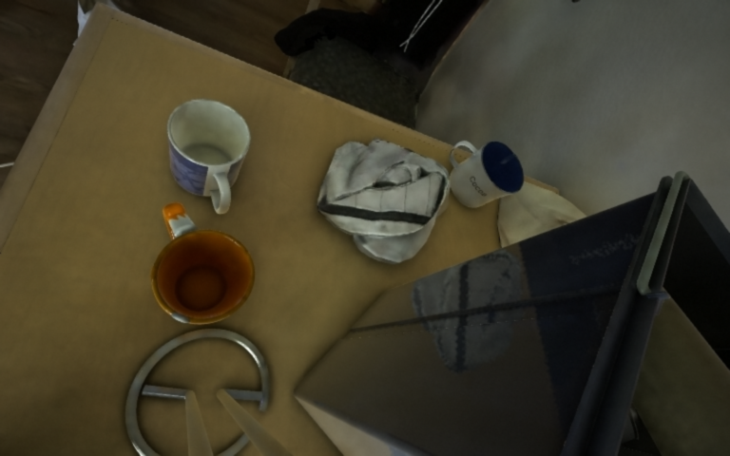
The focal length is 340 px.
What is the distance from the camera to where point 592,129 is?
772mm

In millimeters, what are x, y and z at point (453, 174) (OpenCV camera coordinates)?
(160, -97, 616)

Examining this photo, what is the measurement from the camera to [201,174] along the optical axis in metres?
0.358

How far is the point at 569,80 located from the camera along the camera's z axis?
857 millimetres

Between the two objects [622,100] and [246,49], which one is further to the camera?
[246,49]

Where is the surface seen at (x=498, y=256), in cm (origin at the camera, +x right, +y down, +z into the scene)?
(12.0, 2.6, 30.8)

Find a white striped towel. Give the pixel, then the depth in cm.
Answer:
(385, 192), 47.7 cm

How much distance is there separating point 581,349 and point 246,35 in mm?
1664

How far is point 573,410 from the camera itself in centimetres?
12.9

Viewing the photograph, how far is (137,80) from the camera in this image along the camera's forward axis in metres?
0.424

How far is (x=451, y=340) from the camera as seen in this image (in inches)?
9.42

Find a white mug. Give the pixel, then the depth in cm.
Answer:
(481,171), 55.3 cm

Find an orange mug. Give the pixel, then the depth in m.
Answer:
(181, 276), 0.376 m

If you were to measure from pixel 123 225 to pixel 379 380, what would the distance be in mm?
318

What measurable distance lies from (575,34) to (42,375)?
1182mm

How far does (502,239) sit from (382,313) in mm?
333

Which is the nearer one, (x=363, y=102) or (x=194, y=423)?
(x=194, y=423)

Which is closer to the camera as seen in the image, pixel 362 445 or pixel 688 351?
pixel 688 351

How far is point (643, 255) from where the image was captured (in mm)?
170

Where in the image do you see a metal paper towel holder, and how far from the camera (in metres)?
[249, 423], 0.201 metres

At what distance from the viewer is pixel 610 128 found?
735 millimetres
